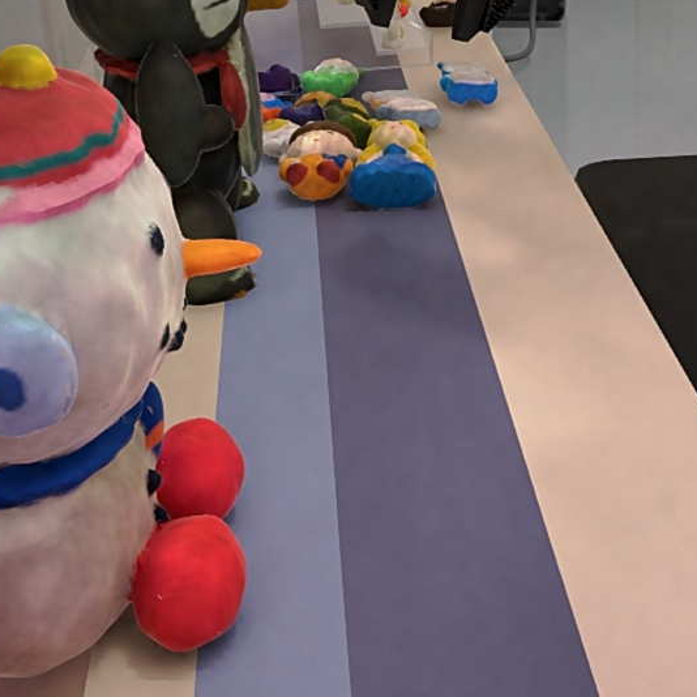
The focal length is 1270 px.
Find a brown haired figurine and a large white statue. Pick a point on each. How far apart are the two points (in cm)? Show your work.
Brown haired figurine: pixel (311, 165), depth ≈ 74.0 cm
Large white statue: pixel (60, 317), depth ≈ 34.7 cm
Gap across the image ≈ 5.1 cm
Depth gap = 74.0 - 34.7 = 39.3 cm
Distance = sqrt(gap across the image^2 + depth gap^2) = sqrt(5.1^2 + 39.3^2) = 39.6 cm
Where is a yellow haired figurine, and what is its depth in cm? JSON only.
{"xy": [411, 167], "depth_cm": 73.1}
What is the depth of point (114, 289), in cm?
36.0
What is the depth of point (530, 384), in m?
0.557
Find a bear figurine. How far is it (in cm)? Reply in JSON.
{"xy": [390, 108], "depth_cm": 84.3}
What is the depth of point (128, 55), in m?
0.625
